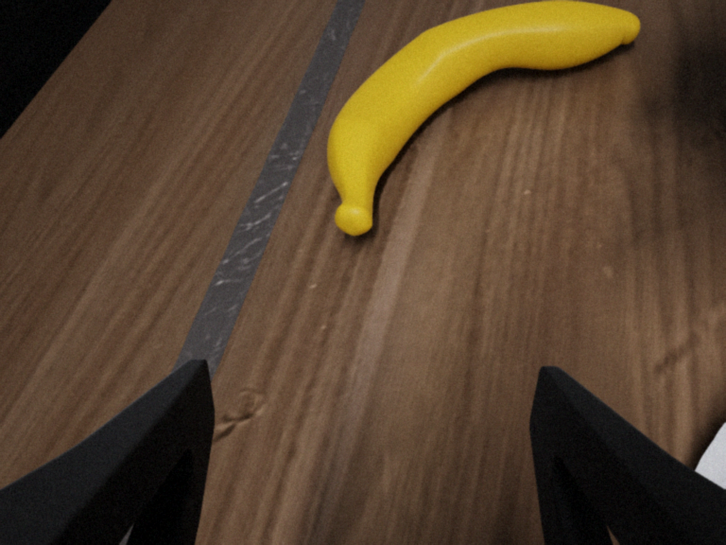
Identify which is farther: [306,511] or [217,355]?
[217,355]

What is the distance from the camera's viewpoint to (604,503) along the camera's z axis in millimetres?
84

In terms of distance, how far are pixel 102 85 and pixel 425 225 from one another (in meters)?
0.31

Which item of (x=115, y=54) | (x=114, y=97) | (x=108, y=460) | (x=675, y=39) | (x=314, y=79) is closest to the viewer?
(x=108, y=460)

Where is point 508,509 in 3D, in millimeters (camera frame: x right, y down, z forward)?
(48, 78, 226)

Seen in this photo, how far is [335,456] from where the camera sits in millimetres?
258

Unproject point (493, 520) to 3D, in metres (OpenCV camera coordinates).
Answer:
(0.043, 0.081, 0.225)

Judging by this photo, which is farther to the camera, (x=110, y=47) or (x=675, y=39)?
(x=110, y=47)

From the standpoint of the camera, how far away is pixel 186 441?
3.99 inches

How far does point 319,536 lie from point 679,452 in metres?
0.12

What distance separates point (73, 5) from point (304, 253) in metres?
0.44

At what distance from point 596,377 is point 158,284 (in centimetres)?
21.7

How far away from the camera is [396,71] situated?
346 mm

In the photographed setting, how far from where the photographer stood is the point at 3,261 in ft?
1.33

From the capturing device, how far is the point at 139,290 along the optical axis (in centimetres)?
35.1

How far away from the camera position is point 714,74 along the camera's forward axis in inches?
12.51

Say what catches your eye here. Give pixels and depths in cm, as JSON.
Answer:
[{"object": "yellow toy banana", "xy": [364, 154], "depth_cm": 31.7}]

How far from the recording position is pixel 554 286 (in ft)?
0.90
